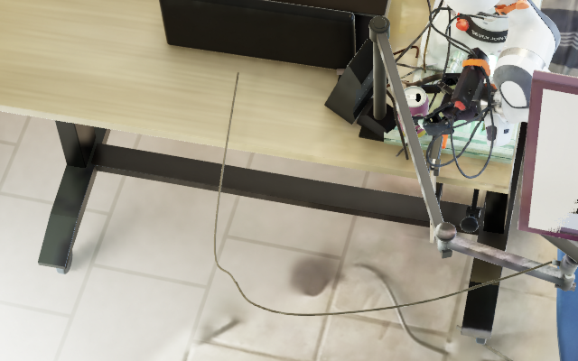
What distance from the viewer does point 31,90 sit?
3.883 metres

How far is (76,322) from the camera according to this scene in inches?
175.83

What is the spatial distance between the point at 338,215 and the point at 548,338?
2.073 feet

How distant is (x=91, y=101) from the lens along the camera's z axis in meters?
3.860

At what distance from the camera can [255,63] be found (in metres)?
3.892

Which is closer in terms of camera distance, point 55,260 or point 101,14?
point 101,14

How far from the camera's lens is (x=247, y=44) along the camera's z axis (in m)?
3.855

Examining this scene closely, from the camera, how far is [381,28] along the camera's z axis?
11.352 feet

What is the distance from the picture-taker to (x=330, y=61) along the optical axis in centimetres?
384.3

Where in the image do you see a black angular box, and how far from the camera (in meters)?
(350, 101), 3.721 meters

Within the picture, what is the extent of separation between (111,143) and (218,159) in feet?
0.958

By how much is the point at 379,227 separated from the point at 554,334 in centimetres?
52.8

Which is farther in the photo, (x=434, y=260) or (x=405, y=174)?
(x=434, y=260)

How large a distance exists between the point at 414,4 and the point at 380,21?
1.664ft

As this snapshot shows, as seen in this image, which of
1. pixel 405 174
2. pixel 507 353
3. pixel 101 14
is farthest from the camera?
pixel 507 353

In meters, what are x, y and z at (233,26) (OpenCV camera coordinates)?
(-0.119, -0.329, 3.810)

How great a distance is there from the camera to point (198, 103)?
151.31 inches

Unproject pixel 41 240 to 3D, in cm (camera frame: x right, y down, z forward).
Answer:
(-64.0, 15.5, 460.0)
